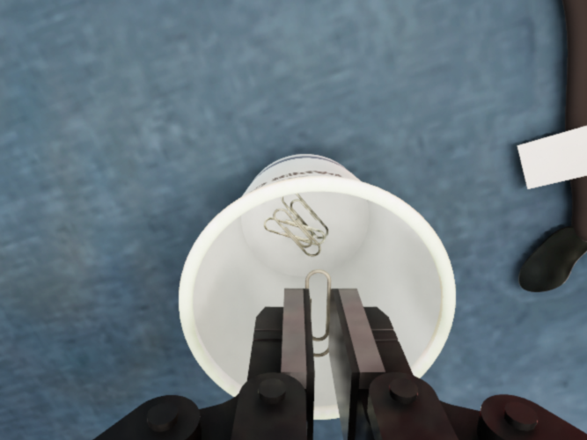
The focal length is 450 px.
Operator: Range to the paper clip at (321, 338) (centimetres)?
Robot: about 12.7 centimetres
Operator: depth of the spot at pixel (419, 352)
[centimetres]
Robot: about 13.6 centimetres
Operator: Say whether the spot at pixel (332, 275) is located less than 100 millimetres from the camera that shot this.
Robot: nope
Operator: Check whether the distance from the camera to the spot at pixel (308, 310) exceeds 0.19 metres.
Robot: nope
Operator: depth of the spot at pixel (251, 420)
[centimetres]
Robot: about 7.4 centimetres
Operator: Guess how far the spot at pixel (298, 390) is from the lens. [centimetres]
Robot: about 8.1 centimetres
